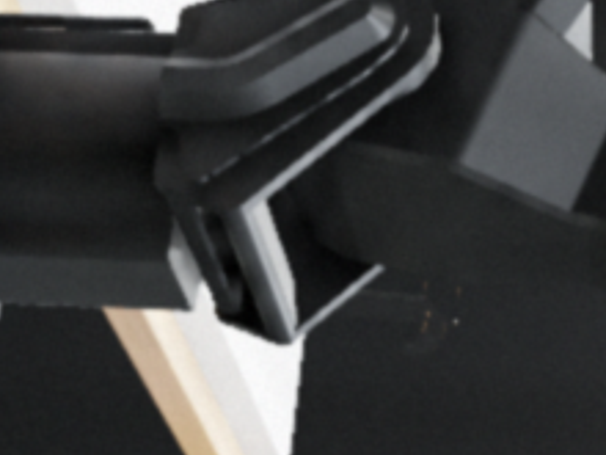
* **pixel 265,282 → pixel 67,285 length (cm):** 4.9
* **depth of pixel 298,277 (cm):** 52.3
* **nearer of pixel 64,403 and pixel 265,282:** pixel 265,282
* **pixel 384,221 depth from viewpoint (cm):** 49.1
